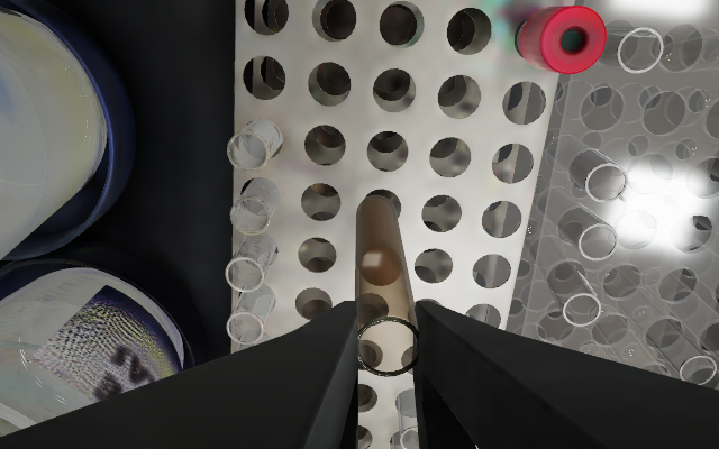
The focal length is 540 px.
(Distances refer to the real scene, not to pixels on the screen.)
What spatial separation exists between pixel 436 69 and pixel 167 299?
0.152m

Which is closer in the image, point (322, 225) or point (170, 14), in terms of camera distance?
point (322, 225)

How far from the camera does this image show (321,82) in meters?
0.212

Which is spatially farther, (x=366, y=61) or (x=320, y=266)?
(x=320, y=266)

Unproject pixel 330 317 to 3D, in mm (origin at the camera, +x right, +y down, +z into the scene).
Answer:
(-4, 13, 76)

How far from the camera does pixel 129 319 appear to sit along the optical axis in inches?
8.51

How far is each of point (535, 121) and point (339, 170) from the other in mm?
61

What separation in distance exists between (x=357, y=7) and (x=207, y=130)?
0.101m

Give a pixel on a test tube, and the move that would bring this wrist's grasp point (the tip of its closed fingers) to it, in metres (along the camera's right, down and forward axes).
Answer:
(374, 254), offset (-0.002, -0.014, 0.015)

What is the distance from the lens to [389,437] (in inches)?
8.08

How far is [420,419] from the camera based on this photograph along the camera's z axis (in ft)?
0.289

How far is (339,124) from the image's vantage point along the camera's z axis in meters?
0.165

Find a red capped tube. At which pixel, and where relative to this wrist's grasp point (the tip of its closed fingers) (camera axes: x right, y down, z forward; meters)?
(542, 47), offset (0.038, -0.062, 0.028)

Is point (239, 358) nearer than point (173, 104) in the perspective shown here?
Yes

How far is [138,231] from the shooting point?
24.5 cm

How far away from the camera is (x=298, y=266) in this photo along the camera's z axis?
182 mm

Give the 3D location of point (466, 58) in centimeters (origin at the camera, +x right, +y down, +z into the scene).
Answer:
(3.1, -4.8, 15.8)

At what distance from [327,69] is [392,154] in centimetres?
4.7

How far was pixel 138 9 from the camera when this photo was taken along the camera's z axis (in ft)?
0.699
